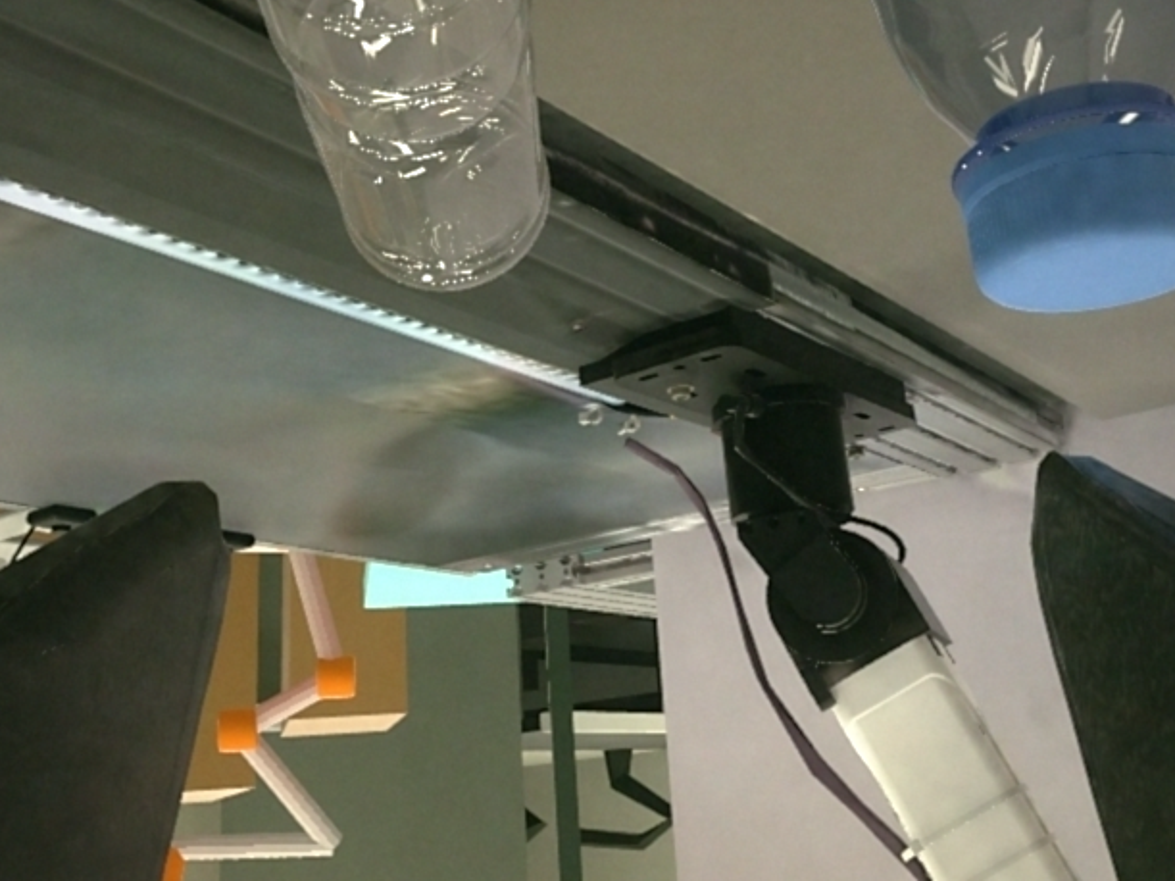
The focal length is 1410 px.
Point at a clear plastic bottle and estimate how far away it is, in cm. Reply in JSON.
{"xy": [445, 143], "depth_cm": 34.5}
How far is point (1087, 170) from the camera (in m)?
0.164
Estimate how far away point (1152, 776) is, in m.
0.120
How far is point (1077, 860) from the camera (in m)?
0.896
